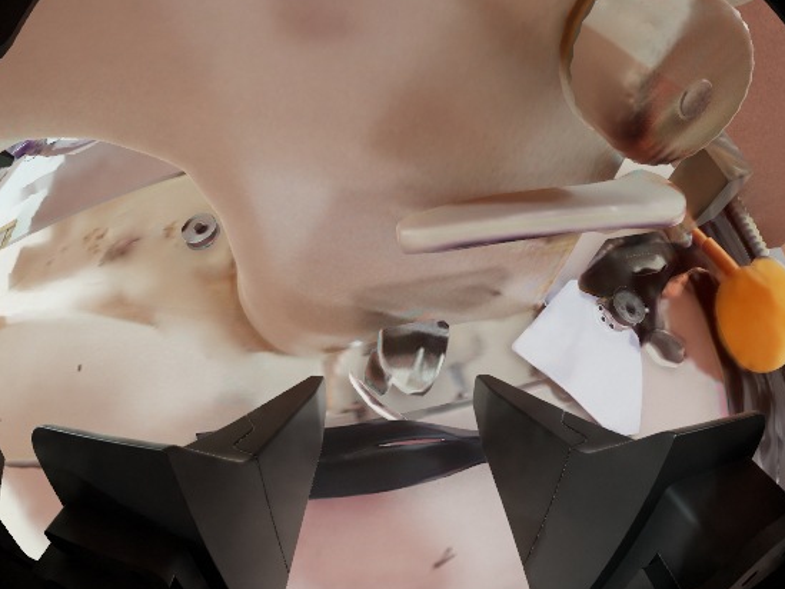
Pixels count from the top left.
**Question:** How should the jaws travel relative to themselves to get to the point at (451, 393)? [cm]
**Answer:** Travel 2.3 cm right, 1.9 cm down and 3.3 cm forward.

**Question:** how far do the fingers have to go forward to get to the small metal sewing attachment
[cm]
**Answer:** Close to 3.9 cm.

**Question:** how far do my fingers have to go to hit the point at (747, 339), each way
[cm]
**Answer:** Estimate: 19.0 cm right, 0.9 cm up and 1.7 cm forward.

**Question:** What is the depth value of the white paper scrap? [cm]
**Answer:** 14.5 cm or so.

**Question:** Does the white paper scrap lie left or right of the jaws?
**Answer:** Easy: right.

